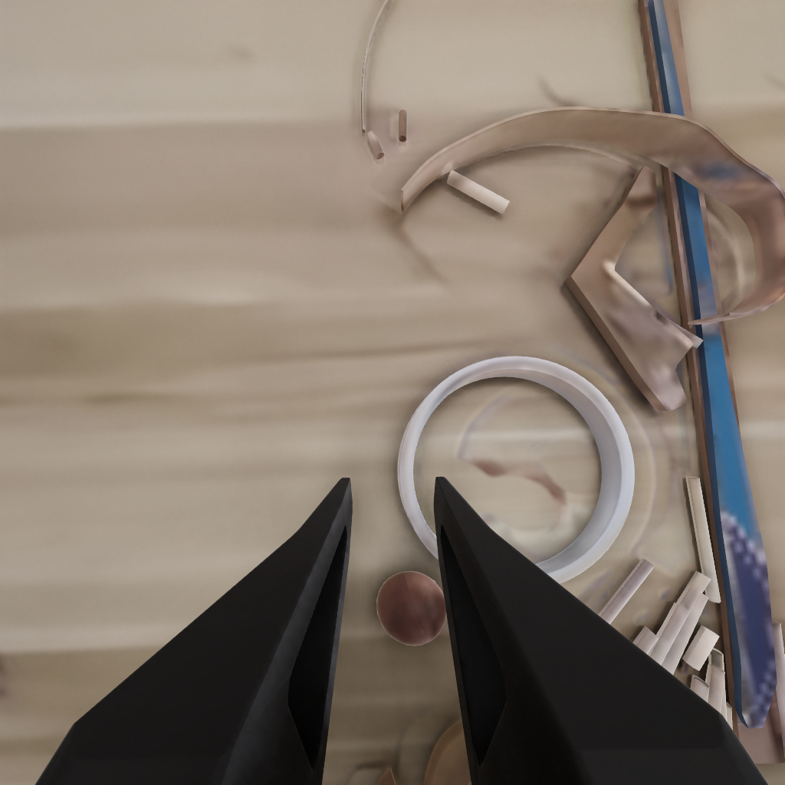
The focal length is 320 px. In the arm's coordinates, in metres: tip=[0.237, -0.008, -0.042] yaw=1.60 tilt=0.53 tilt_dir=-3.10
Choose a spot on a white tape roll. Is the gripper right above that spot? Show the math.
White tape roll: pixel (605, 438)
Going straight down, the gripper lands at: (392, 474)
Offset right in the picture ≈ 0.086 m
Offset up in the picture ≈ 0.014 m
Picture right, in the arm's axes = (cos(yaw), sin(yaw)) = (cos(1.60), sin(1.60)) = (-0.029, 1.000)
Picture up, in the arm's axes = (-sin(yaw), cos(yaw)) = (-1.000, -0.029)
Move = offset right × picture right + offset up × picture up = 0.086 × (-0.029, 1.000) + 0.014 × (-1.000, -0.029) = (-0.016, 0.086) m
Goal = tip + move = (0.237, -0.008) + (-0.016, 0.086) = (0.221, 0.078) m
Length of the move = √((-0.016)² + 0.086²) = 0.087 m
Lined up (within 0.02 m)? 0.087 ≥ 0.02, so no
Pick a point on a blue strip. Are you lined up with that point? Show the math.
Blue strip: pixel (731, 484)
Going straight down, the gripper lands at: (392, 474)
Offset right in the picture ≈ 0.137 m
Offset up in the picture ≈ -0.004 m
Picture right, in the arm's axes = (cos(yaw), sin(yaw)) = (cos(1.60), sin(1.60)) = (-0.029, 1.000)
Picture up, in the arm's axes = (-sin(yaw), cos(yaw)) = (-1.000, -0.029)
Move = offset right × picture right + offset up × picture up = 0.137 × (-0.029, 1.000) + (-0.004) × (-1.000, -0.029) = (0.000, 0.137) m
Goal = tip + move = (0.237, -0.008) + (0.000, 0.137) = (0.237, 0.129) m
Length of the move = √(0.000² + 0.137²) = 0.137 m
Lined up (within 0.02 m)? 0.137 ≥ 0.02, so no
